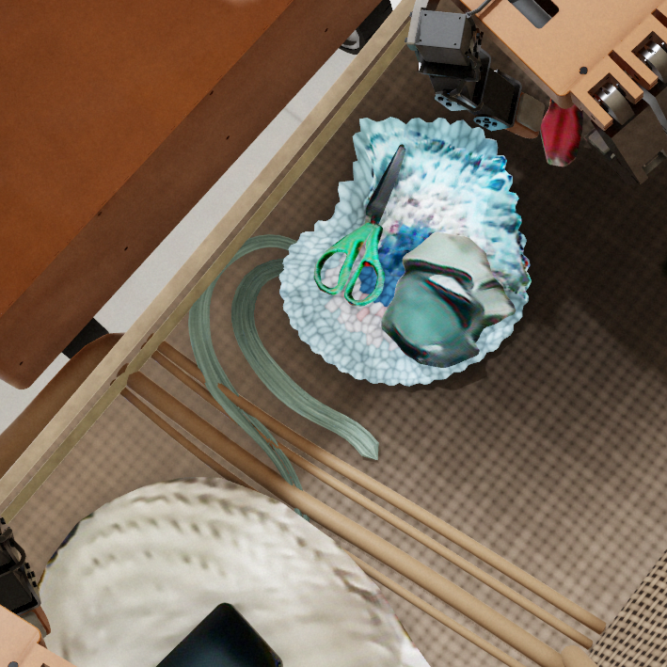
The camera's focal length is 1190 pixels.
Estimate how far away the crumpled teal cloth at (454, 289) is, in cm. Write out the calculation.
Real span: about 10.0 cm
Opposite edges: (401, 349), (486, 254)
Span in pixels = sqrt((486 - 401)^2 + (349 - 254)^2) = 127 px
Distance = focal length * real span / span in pixels = 1190 * 10.0 / 127 = 93.7 cm
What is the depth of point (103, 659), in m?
0.880
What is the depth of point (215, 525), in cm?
89.0
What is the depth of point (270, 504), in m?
0.888
